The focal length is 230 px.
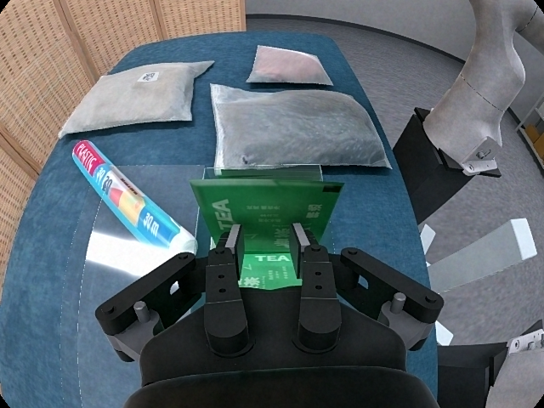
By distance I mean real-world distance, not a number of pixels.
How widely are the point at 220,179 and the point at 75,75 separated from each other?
42.66 inches

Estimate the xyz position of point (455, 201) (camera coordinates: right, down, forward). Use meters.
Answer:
(1.193, -0.014, 1.158)

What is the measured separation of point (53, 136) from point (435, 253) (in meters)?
1.867

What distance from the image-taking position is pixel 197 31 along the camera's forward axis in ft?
3.386

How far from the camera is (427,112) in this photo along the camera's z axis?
0.400 m

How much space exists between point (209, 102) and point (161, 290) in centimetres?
38.2

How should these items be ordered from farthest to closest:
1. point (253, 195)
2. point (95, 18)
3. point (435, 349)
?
point (95, 18) → point (435, 349) → point (253, 195)

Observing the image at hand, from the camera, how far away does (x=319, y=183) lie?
0.126 metres

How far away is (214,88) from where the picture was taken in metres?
0.377

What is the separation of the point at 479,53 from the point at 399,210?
301 millimetres

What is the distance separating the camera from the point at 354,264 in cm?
10.0

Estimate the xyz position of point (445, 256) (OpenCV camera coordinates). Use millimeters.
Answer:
(955, 287, 982)

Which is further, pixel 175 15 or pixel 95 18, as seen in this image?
pixel 175 15

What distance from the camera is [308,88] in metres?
0.415

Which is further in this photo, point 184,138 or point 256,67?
point 256,67

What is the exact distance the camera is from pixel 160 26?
912 millimetres

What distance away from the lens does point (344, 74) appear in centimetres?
45.9

